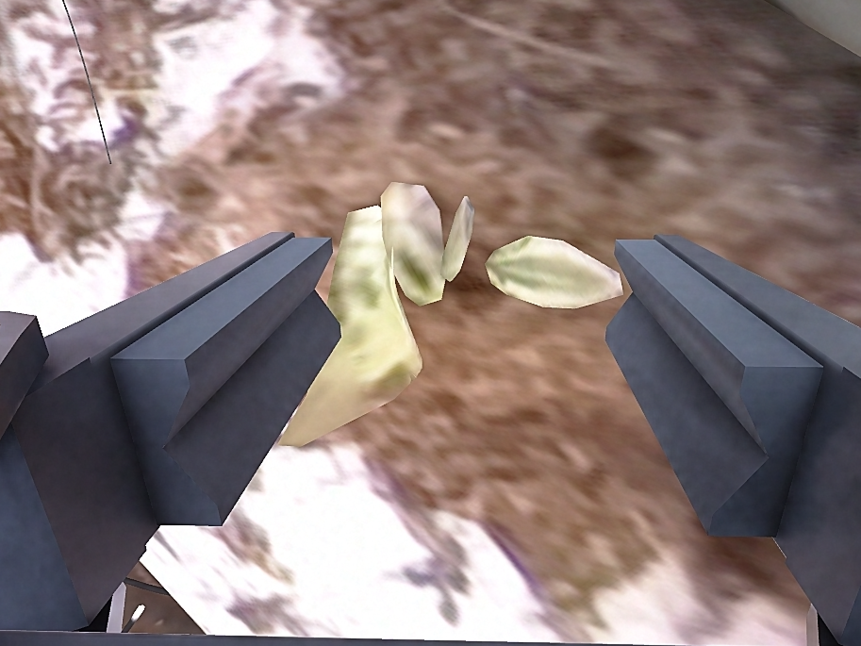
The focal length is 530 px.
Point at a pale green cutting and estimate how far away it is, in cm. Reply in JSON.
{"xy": [420, 256], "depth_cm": 19.2}
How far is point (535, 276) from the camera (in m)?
0.173
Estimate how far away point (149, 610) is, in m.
0.774
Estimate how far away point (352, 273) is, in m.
0.205
